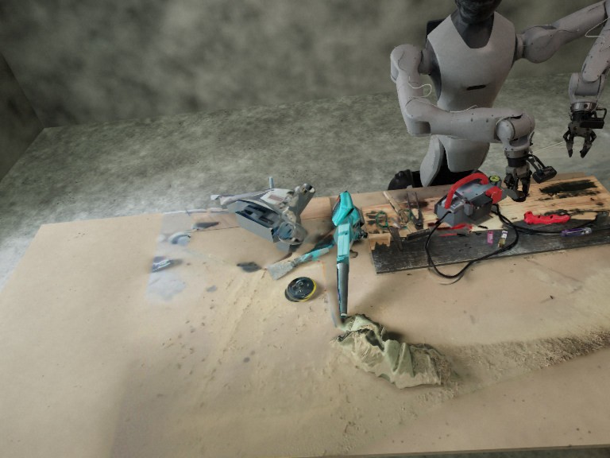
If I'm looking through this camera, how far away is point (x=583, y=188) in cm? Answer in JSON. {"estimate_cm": 177}
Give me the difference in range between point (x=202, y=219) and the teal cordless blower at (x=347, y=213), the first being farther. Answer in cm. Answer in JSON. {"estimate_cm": 35}
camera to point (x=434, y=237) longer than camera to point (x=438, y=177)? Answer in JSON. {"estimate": false}
